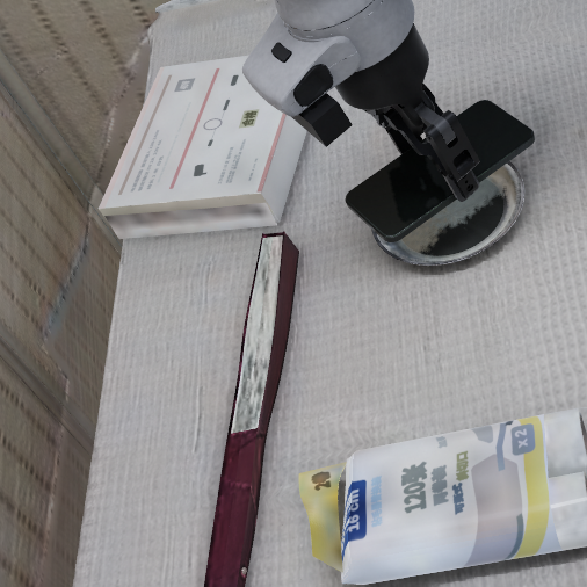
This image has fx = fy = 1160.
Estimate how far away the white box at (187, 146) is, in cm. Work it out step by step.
True size: about 18.1 cm
Edge pixels: (123, 152), (305, 136)
Size in pixels = sqrt((305 - 123)^2 + (152 - 136)^2) = 183 px
Distance = focal length * true size / size in pixels = 1160 * 18.1 / 183 = 114.7 cm
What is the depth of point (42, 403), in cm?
128.1
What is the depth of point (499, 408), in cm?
86.2
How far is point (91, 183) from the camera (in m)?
1.720
